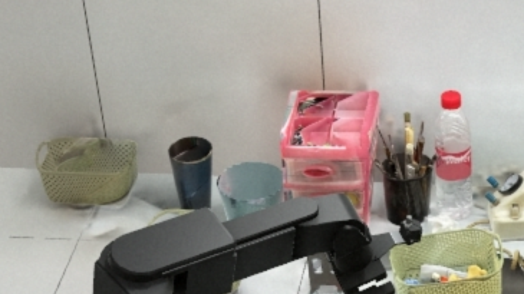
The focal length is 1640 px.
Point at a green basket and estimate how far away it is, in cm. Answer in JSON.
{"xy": [73, 177], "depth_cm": 284.0}
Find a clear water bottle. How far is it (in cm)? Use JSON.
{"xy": [447, 134], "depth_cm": 265.5}
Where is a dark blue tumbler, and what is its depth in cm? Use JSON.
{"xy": [198, 151], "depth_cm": 281.9}
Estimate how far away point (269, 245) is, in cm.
222.8
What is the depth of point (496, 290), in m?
2.52
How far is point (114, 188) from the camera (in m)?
2.84
